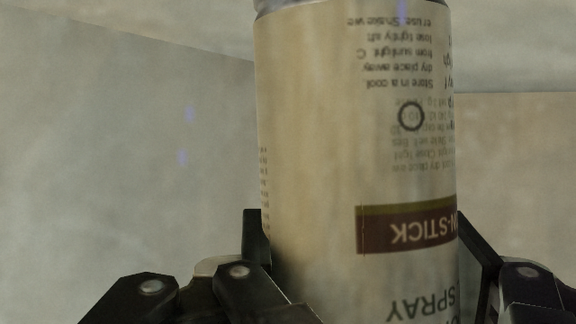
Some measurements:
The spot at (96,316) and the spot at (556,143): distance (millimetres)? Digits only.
525

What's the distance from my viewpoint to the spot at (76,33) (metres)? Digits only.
0.246

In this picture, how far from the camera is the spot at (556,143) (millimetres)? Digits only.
531

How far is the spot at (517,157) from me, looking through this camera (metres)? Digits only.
0.550

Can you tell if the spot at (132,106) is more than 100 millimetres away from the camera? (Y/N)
Y

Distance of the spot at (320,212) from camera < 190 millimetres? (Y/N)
Y

